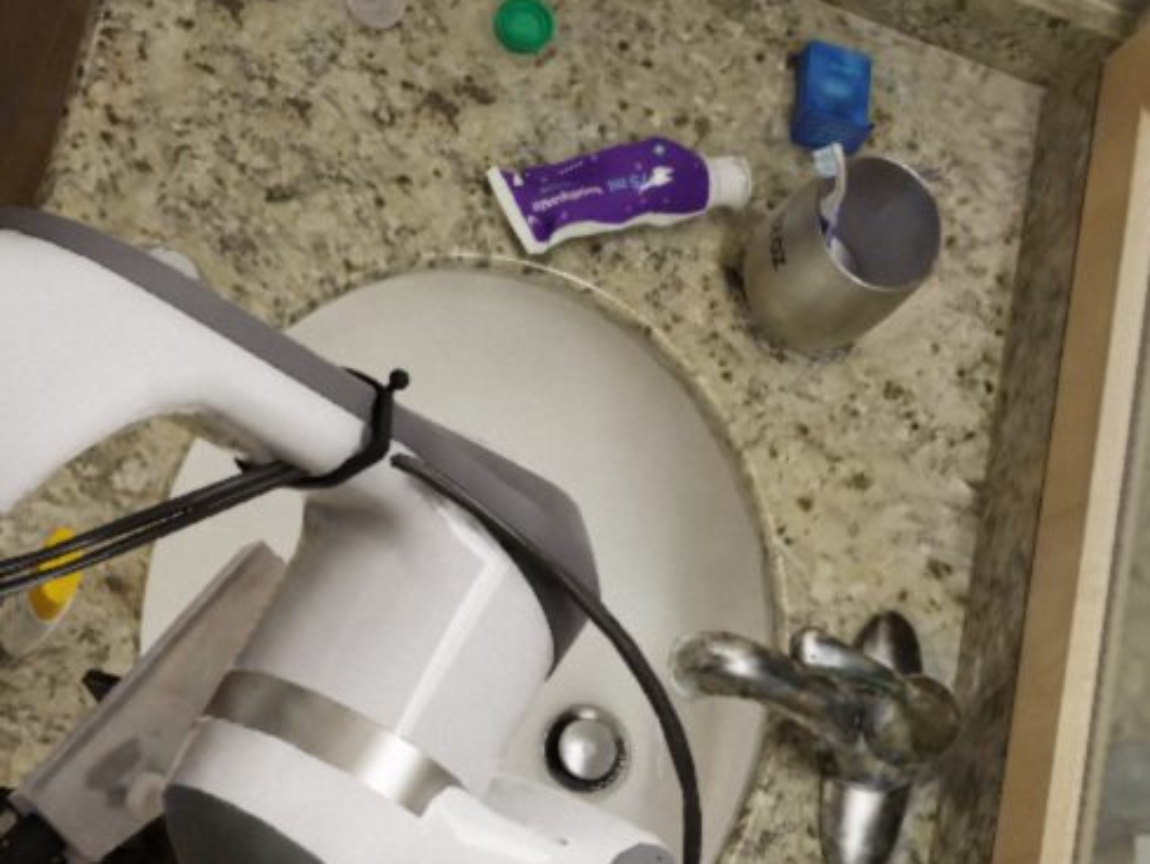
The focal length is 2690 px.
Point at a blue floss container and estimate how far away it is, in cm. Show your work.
Pixel: (831, 118)
Opposite edges: (796, 93), (868, 103)
Size in the image = √((868 − 796)² + (103 − 93)²) = 73 px
Physical size ≈ 4.3 cm
Depth = focal length × physical size ÷ size in the image = 2690 × 4.3 ÷ 73 = 158.5 cm
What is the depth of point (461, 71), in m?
1.488
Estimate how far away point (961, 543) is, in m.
1.554
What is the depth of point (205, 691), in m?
0.985
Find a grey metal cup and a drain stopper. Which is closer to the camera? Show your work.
Grey metal cup: at (855, 285), depth ≈ 143.5 cm
Drain stopper: at (583, 752), depth ≈ 158.5 cm
Comparison: 143.5 < 158.5
Closer: grey metal cup
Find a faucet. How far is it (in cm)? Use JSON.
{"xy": [759, 675], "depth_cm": 139.3}
